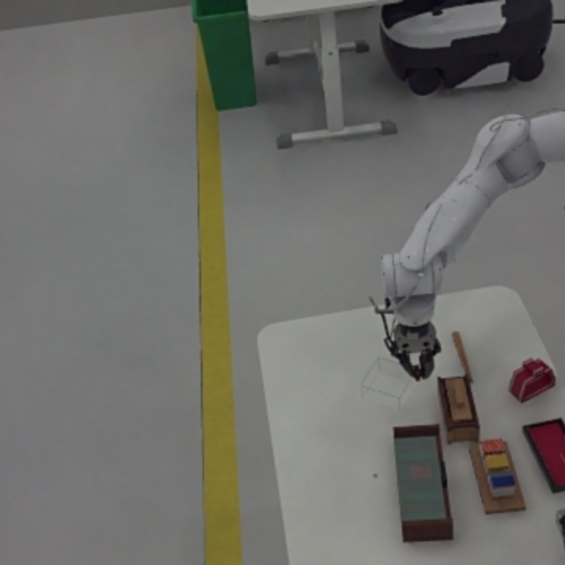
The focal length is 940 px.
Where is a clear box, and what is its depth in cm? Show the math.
Position in the image: (382, 379)
Edges: (367, 372), (409, 398)
Apparent size = √((409 − 367)² + (398 − 372)²) = 49 px
Actual size ≈ 10.1 cm
Depth = focal length × actual size ÷ apparent size = 940 × 10.1 ÷ 49 = 193.8 cm
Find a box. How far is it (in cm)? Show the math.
Position in the image: (424, 485)
Edges: (398, 485), (447, 481)
Apparent size = √((447 − 398)² + (485 − 481)²) = 49 px
Actual size ≈ 8.9 cm
Depth = focal length × actual size ÷ apparent size = 940 × 8.9 ÷ 49 = 170.7 cm
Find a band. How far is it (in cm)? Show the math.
Position in the image: (521, 380)
Edges: (508, 390), (550, 368)
Apparent size = √((550 − 508)² + (390 − 368)²) = 47 px
Actual size ≈ 9.4 cm
Depth = focal length × actual size ÷ apparent size = 940 × 9.4 ÷ 47 = 188.0 cm
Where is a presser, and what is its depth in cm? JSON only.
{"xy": [455, 396], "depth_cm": 181.8}
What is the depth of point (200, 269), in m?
3.423
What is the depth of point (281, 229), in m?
3.554
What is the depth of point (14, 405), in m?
2.987
